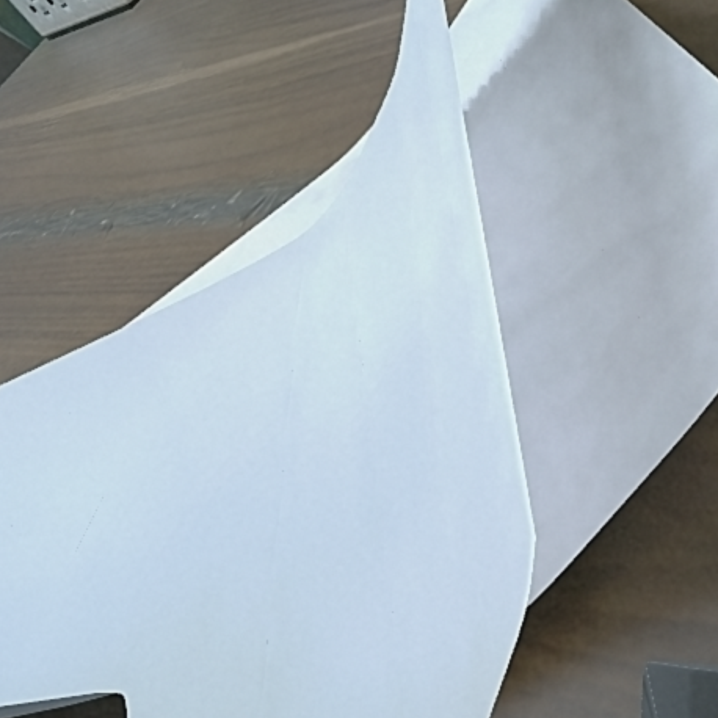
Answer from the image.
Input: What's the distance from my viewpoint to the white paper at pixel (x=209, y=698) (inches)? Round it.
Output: The camera is 10 in from the white paper at pixel (x=209, y=698).
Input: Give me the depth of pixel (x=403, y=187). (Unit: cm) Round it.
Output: Somewhere near 30 cm.
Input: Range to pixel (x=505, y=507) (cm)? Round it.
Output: About 16 cm.
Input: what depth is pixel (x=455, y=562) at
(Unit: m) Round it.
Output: Pixel (x=455, y=562) sits about 0.19 m away.
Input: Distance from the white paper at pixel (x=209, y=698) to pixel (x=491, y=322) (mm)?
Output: Just about 128 mm.
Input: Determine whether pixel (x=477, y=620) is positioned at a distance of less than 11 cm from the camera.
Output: no
